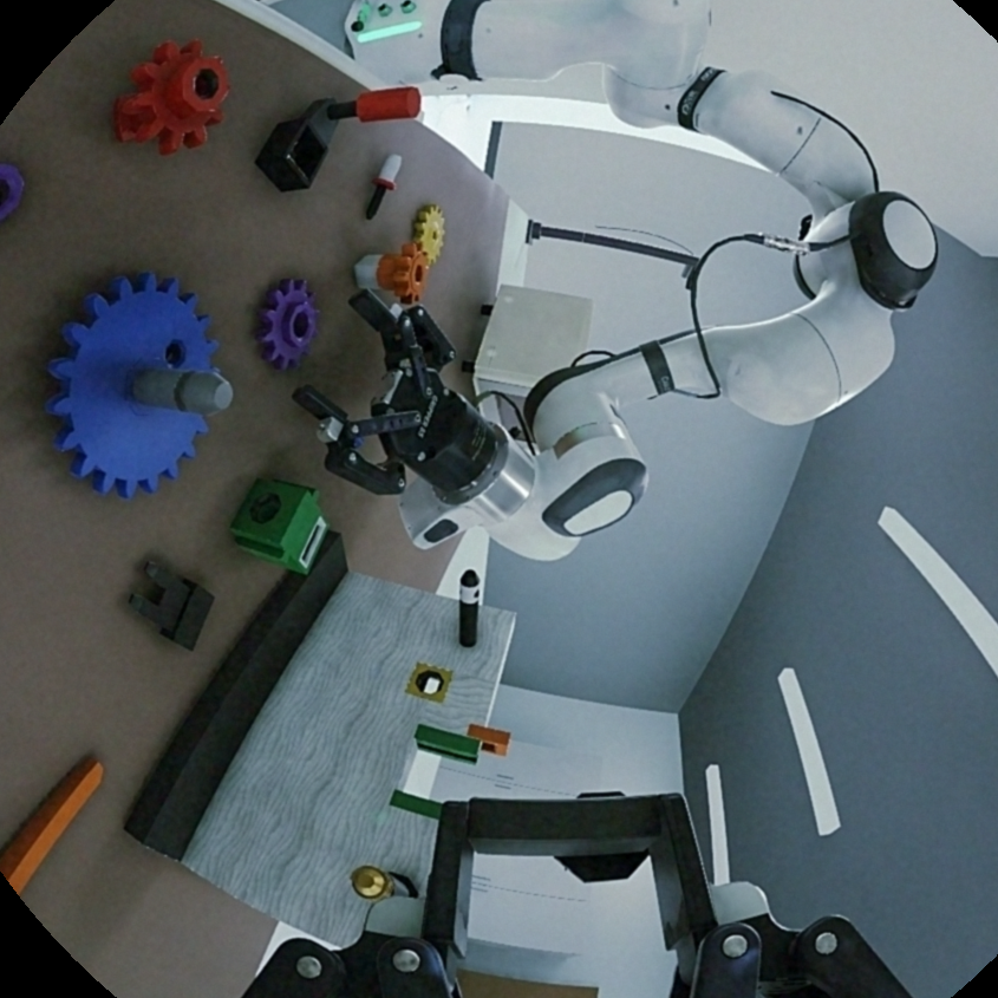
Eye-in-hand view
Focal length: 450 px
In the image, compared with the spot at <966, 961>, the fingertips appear higher.
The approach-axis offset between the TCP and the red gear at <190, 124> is 84mm.
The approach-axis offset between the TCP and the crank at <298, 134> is 178mm.
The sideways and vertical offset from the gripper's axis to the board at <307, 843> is 159mm left and 181mm down.
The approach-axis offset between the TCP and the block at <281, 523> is 181mm.
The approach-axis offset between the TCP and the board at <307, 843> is 60mm.
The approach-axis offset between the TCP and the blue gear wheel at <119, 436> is 76mm.
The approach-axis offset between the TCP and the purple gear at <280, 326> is 214mm.
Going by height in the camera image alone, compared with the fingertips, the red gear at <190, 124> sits higher.
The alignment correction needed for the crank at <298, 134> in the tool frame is 150mm left and 257mm up.
